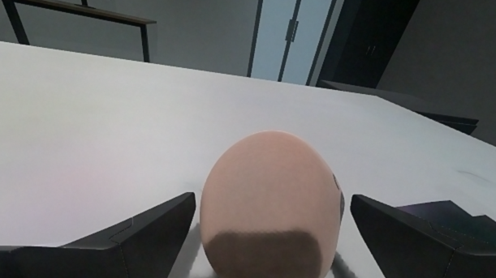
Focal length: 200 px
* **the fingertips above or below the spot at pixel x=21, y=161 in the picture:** Below.
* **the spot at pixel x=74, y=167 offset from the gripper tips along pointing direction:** 6 cm.
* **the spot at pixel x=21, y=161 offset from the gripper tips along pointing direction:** 5 cm.
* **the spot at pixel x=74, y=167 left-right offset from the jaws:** 16 cm left.
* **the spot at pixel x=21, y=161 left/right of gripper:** Left.
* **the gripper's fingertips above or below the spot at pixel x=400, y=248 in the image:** Above.
